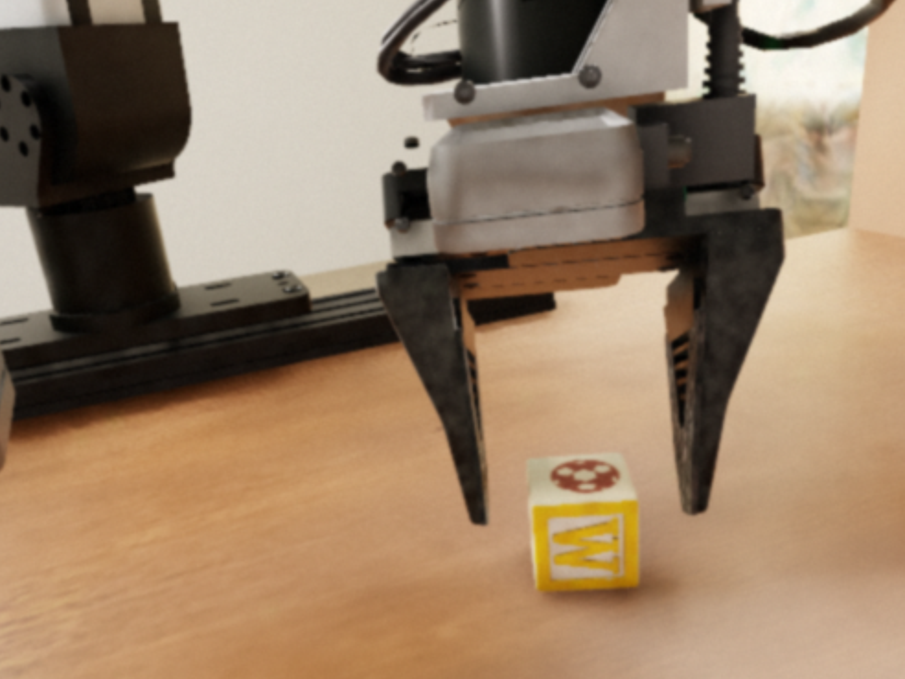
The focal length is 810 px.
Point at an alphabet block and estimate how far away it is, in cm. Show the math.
Position in the image: (600, 551)
Opposite edges: (579, 454), (588, 588)
Span in pixels = √((588 - 579)² + (588 - 454)²) = 134 px
Physical span ≈ 4.1 cm
Depth = focal length × physical span / span in pixels = 810 × 4.1 / 134 = 24.8 cm
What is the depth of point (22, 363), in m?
0.40
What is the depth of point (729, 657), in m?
0.21
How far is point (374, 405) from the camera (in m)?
0.39
